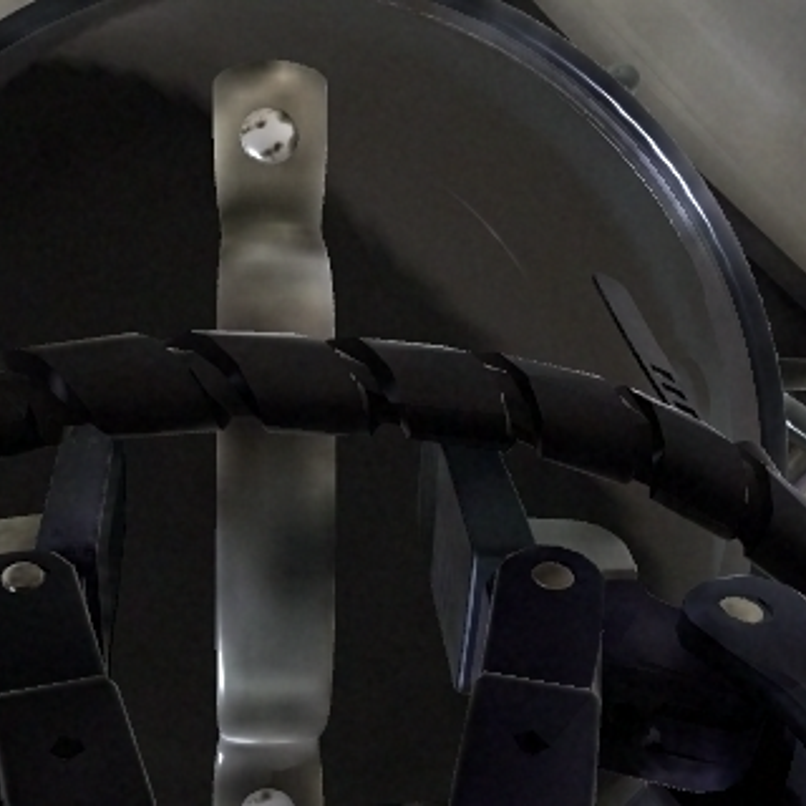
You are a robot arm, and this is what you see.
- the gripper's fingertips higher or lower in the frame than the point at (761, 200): lower
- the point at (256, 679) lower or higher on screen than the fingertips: lower
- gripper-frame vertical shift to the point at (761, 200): 2.4 cm down
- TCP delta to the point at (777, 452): 8.0 cm to the right, 1.1 cm down, 1.7 cm forward
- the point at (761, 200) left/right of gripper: right
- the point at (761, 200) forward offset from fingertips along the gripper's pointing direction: 15.8 cm
